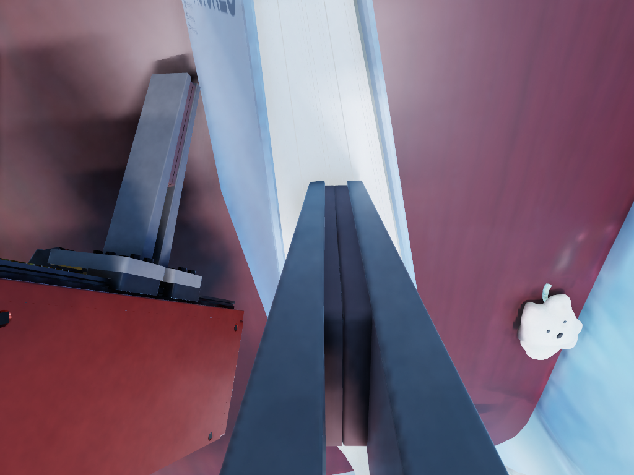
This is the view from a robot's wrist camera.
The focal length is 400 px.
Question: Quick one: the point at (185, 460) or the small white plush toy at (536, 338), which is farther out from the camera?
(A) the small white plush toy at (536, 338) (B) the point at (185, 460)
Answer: B

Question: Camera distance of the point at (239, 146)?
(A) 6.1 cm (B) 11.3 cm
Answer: B

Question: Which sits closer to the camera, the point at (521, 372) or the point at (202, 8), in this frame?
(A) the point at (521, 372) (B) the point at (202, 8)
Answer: B

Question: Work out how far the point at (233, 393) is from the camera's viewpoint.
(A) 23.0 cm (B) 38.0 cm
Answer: B

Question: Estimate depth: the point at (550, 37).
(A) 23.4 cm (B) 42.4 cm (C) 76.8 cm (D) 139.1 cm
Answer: A

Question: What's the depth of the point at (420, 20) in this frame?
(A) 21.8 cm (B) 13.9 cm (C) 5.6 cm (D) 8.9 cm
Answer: A

